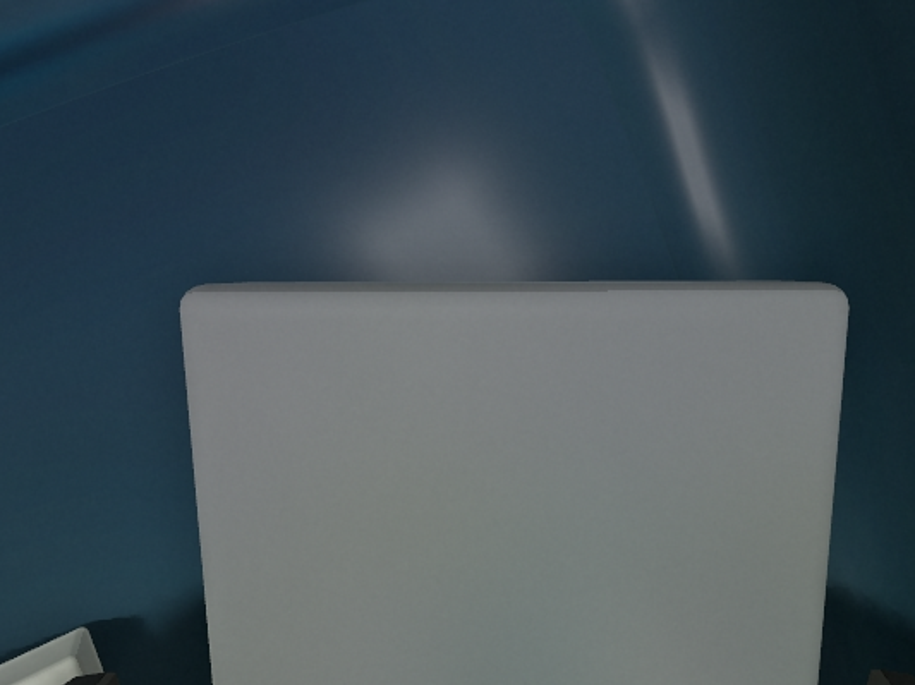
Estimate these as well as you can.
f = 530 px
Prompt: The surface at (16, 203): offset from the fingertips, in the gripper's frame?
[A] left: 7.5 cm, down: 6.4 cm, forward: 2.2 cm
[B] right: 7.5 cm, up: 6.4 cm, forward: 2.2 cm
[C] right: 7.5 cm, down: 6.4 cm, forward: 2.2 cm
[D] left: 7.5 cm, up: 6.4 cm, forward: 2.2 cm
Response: [D]

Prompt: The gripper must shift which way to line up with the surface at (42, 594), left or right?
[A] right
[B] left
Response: [B]

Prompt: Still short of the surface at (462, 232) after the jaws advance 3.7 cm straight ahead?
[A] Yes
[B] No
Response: [B]

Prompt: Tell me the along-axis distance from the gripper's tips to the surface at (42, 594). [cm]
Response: 0.7 cm

